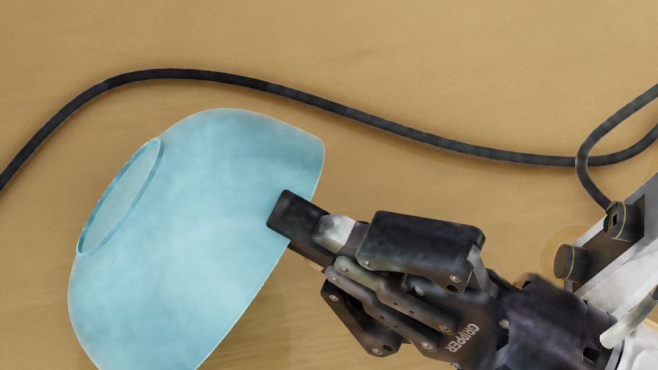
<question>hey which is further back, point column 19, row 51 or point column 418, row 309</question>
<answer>point column 19, row 51</answer>
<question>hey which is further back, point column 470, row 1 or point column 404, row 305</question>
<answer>point column 470, row 1</answer>
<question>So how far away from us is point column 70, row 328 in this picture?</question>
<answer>1.25 m</answer>
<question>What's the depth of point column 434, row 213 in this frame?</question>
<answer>1.30 m</answer>
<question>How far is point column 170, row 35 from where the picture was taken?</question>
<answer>1.35 m</answer>
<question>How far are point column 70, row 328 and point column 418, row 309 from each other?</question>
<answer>0.24 m</answer>
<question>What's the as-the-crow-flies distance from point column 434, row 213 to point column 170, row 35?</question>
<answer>0.19 m</answer>
